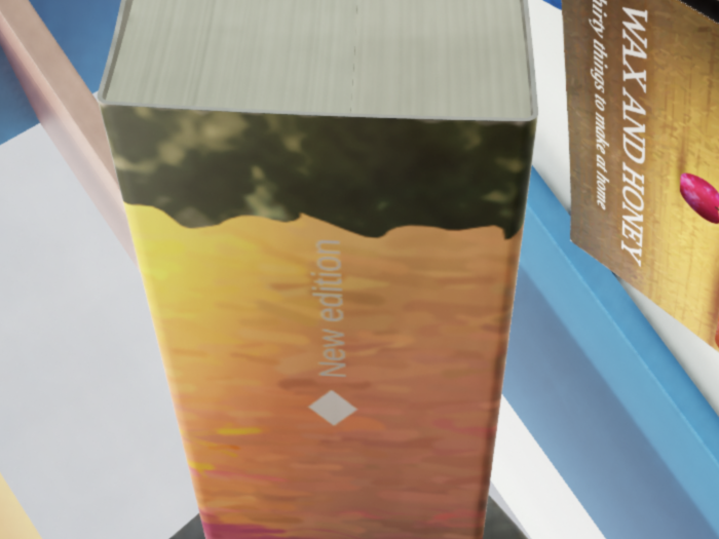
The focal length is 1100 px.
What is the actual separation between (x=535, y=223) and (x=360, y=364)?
37.8 cm

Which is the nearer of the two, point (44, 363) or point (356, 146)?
point (356, 146)

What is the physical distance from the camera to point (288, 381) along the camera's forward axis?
0.08 meters

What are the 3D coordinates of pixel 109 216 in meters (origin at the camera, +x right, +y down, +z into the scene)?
(-0.131, -0.027, 0.585)

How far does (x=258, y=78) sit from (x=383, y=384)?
0.03m

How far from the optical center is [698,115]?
28.7 cm

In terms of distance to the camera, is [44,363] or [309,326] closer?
[309,326]

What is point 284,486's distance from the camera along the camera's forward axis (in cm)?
9.3

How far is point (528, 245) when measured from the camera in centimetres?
47.0

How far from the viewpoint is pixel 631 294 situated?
0.44 m

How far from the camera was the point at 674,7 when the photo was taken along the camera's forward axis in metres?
0.27

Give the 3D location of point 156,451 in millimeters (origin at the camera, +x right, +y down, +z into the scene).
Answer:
(-154, 138, 834)

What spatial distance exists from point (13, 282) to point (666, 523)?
552 millimetres

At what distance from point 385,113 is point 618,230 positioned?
30.7cm

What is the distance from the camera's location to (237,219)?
0.07m

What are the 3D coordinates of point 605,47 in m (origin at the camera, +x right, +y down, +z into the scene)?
(0.068, -0.061, 0.304)

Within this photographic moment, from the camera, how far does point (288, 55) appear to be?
0.224 feet

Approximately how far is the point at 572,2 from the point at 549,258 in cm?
16.9

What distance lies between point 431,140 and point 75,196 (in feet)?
2.79

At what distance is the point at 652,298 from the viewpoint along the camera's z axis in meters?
0.37
